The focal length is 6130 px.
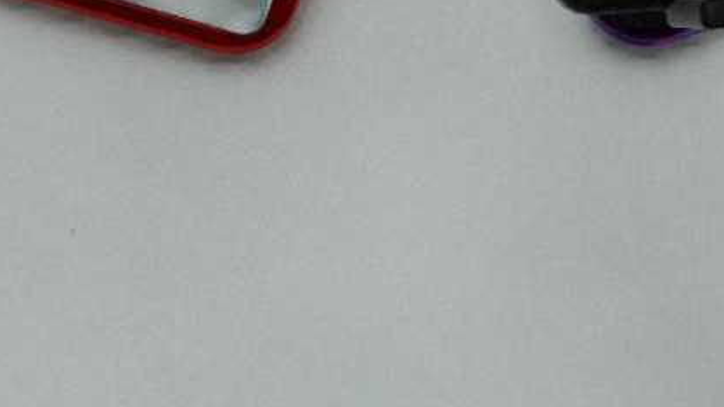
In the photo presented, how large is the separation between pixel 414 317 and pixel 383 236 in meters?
0.028

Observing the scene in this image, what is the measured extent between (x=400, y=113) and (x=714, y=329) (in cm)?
11.5

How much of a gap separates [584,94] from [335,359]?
11.3cm

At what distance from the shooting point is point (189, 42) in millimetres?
1817

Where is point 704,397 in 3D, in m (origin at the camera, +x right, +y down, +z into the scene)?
(0.099, 0.056, 1.778)

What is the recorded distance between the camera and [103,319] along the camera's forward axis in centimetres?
178.9

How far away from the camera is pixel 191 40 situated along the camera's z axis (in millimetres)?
1815

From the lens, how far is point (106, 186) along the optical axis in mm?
1807

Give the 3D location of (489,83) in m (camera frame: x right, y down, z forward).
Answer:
(0.038, -0.035, 1.820)

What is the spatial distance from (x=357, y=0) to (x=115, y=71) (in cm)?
7.6

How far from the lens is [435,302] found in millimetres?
1791

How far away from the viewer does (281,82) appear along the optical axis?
1.820 m

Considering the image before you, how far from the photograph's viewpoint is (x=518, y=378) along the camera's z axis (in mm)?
1780

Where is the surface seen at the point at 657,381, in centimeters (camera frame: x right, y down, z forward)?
(8.5, 5.2, 178.0)

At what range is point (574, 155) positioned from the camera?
1810 millimetres

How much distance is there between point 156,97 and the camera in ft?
5.966
